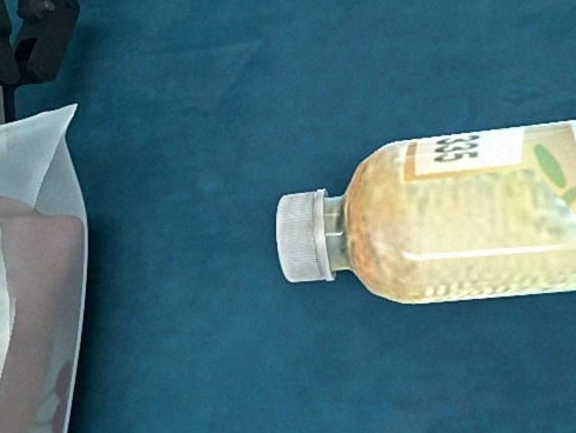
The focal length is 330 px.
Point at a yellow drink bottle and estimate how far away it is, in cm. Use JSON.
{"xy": [484, 225], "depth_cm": 10.1}
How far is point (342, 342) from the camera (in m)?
0.149
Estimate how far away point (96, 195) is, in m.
0.187
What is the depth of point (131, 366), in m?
0.156
